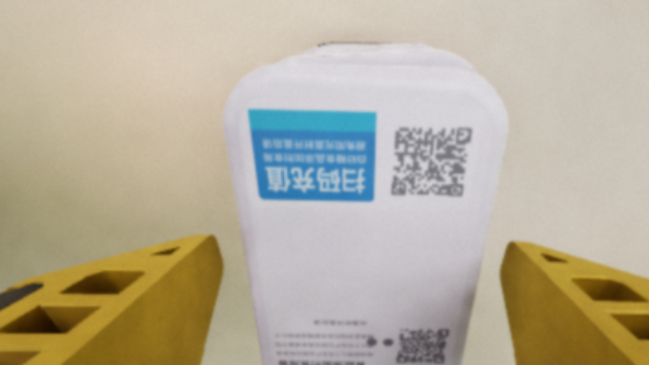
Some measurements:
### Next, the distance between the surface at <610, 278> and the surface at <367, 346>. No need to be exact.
About 6 centimetres.

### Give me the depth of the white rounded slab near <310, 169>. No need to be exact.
About 7 centimetres.

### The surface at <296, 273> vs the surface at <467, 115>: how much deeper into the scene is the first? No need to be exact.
About 2 centimetres.

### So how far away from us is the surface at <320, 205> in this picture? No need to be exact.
About 8 centimetres.

